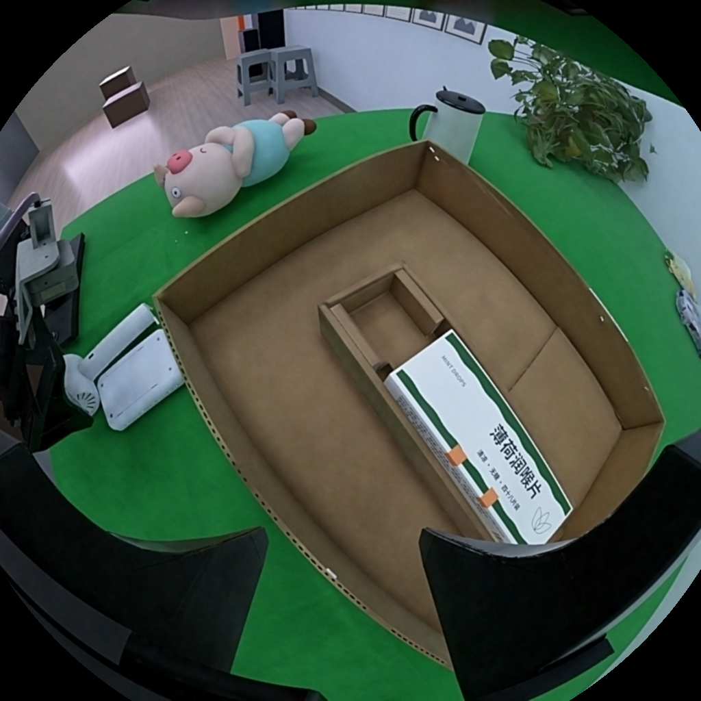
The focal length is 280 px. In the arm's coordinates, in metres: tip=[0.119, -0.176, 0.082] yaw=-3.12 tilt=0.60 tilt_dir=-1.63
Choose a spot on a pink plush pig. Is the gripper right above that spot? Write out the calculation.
Pink plush pig: at (258, 153)
Spot straight below the gripper: (338, 490)
Offset right in the picture ≈ -0.103 m
Offset up in the picture ≈ 0.355 m
Picture right, in the arm's axes = (cos(yaw), sin(yaw)) = (cos(-3.12), sin(-3.12)) = (-1.000, -0.022)
Picture up, in the arm's axes = (-sin(yaw), cos(yaw)) = (0.022, -1.000)
Move = offset right × picture right + offset up × picture up = -0.103 × (-1.000, -0.022) + 0.355 × (0.022, -1.000) = (0.111, -0.353) m
Target = tip + move = (0.119, -0.176) + (0.111, -0.353) = (0.230, -0.529) m
Distance to move = √(0.111² + (-0.353)²) = 0.370 m
Lined up (within 0.02 m)? 0.370 ≥ 0.02, so no
